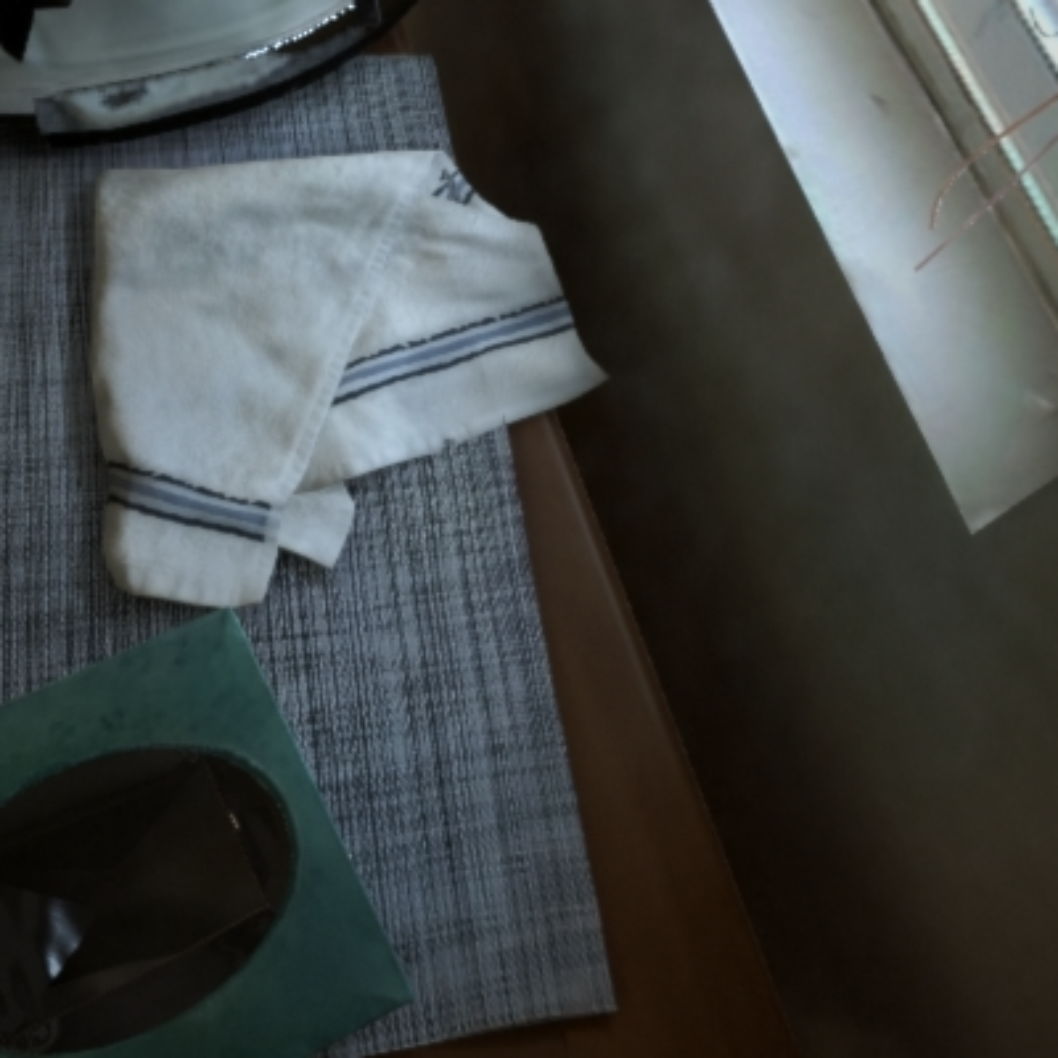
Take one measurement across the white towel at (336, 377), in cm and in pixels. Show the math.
Real size ≈ 21.4 cm
Edge pixels: (92, 394), (592, 360)
Apparent size = √((592 - 92)² + (394 - 360)²) = 501 px
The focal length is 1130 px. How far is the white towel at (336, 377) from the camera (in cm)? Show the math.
Depth = focal length × real size / apparent size = 1130 × 21.4 / 501 = 48.3 cm
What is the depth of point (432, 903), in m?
0.41
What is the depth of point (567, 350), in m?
0.51
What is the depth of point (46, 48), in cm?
47.0
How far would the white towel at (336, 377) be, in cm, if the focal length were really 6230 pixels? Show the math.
Depth = focal length × real size / apparent size = 6230 × 21.4 / 501 = 266.1 cm
